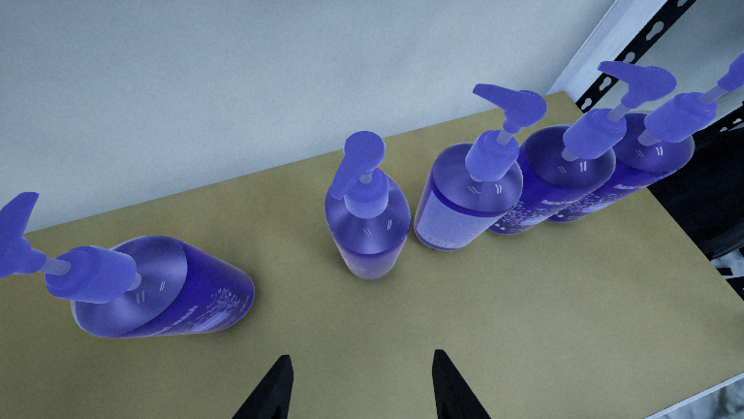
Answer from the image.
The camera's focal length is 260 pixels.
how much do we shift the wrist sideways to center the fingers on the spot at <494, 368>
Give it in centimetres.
12.9 centimetres to the right.
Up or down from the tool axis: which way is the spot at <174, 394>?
Down.
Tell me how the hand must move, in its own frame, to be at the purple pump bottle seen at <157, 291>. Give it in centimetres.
13.4 centimetres to the left / 2.4 centimetres down / 6.2 centimetres forward.
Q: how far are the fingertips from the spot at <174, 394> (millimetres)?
277 millimetres.
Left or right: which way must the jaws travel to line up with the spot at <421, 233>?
Right.
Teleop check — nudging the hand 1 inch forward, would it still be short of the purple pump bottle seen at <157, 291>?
Yes.
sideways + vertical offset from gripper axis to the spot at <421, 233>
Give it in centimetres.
6.0 centimetres to the right / 5.9 centimetres down.
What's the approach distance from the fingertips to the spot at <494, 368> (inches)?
4.0 inches.
